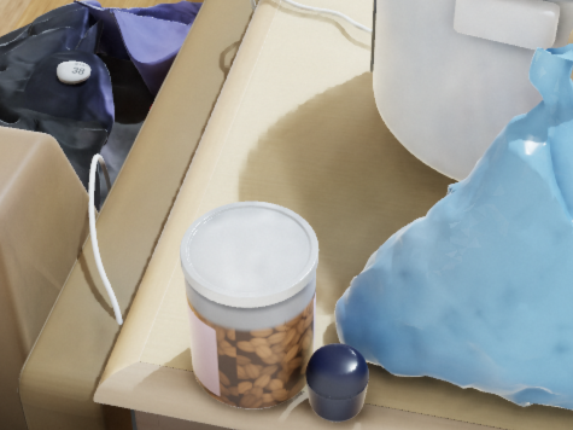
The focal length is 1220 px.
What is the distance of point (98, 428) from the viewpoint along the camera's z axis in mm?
960

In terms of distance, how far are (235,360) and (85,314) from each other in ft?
0.809

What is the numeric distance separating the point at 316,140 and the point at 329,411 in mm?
300

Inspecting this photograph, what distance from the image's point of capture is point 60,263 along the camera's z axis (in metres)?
1.014

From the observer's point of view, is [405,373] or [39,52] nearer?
[405,373]

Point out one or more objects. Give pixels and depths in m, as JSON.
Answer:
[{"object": "jar", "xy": [262, 350], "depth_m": 0.781}, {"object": "dark blue container", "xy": [329, 373], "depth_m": 0.786}, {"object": "blue plastic bag", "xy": [452, 296], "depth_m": 0.784}]

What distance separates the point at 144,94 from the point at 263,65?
0.391 meters

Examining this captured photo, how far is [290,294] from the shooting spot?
754mm

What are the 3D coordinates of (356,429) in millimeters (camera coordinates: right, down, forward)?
(47, 143, 817)

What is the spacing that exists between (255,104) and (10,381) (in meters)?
0.317

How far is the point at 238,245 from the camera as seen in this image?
30.69 inches

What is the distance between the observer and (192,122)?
46.34 inches

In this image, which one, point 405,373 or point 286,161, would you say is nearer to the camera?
point 405,373

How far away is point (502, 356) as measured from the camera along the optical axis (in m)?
0.770

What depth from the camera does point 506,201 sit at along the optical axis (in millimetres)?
755

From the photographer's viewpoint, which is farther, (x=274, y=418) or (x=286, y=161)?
(x=286, y=161)

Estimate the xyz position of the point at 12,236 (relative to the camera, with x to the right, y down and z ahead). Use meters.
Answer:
(-0.204, 0.016, 0.900)

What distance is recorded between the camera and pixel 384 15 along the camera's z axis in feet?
3.093
